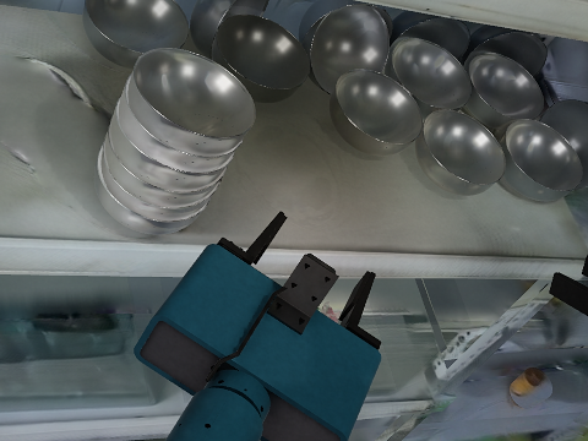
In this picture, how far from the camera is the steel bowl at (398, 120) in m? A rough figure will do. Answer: It's about 1.20 m away.
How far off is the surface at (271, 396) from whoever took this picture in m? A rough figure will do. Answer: It's about 0.60 m away.
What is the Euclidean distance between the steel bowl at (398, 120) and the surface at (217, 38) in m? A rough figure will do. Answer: ~0.24 m
